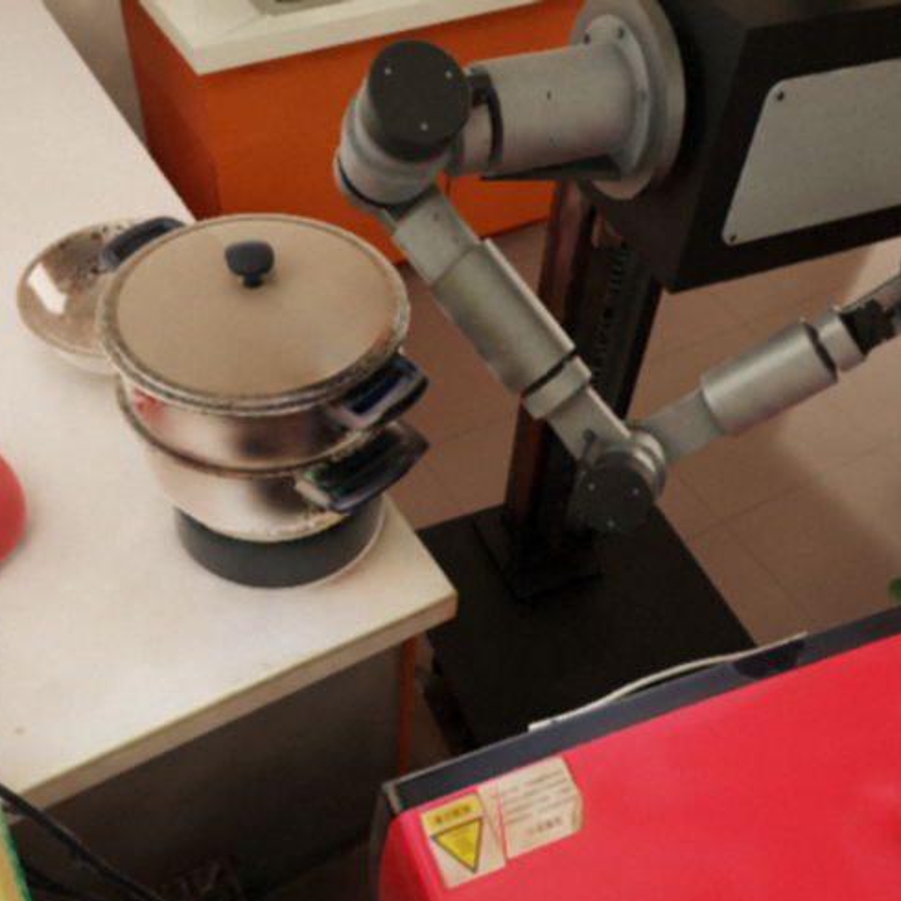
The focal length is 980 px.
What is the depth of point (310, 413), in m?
0.887
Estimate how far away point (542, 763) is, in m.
0.678
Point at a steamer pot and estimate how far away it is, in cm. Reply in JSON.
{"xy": [303, 505], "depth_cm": 98.2}
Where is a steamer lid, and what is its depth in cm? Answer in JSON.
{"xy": [205, 341], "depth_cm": 88.1}
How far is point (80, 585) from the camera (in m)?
1.101
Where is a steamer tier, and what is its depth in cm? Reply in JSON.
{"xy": [295, 444], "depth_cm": 91.0}
